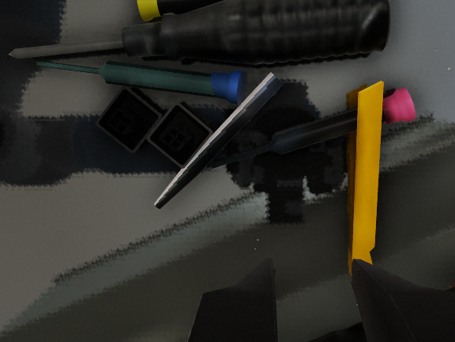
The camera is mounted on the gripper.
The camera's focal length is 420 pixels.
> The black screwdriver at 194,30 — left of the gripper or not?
Yes
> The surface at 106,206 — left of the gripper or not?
Yes
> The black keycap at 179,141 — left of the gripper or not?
Yes
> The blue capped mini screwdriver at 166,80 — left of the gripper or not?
Yes
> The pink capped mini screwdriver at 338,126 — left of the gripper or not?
No
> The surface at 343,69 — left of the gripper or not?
No
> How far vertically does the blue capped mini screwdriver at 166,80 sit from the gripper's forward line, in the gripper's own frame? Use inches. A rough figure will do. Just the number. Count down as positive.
-2
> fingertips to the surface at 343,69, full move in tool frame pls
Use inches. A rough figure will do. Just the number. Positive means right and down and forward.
[1, -2, 2]
